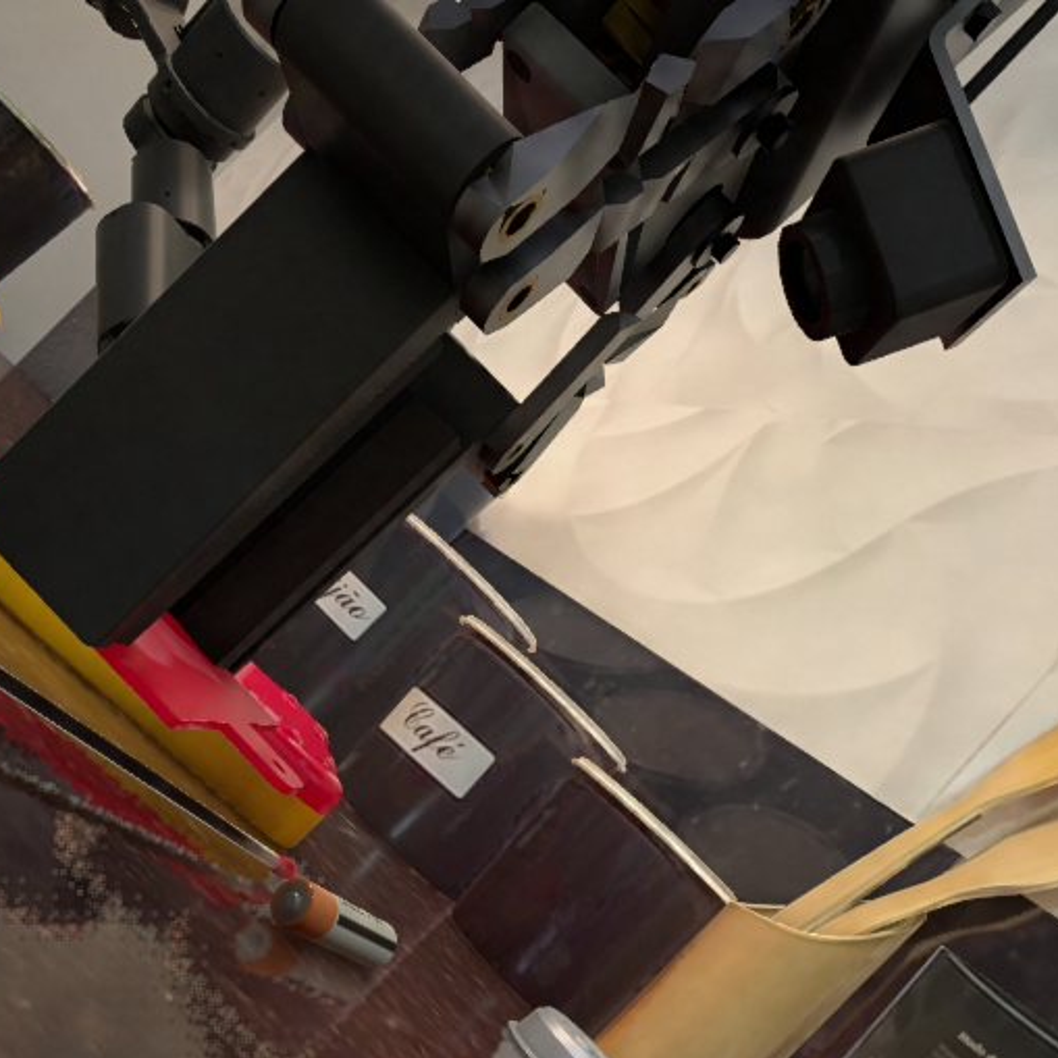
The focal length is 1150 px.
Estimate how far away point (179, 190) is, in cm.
63.9
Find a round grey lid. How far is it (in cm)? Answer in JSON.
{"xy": [560, 1048], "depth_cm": 43.1}
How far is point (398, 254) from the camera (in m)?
0.126
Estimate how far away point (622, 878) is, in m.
0.538
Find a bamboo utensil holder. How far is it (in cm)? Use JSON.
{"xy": [691, 1046], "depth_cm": 50.7}
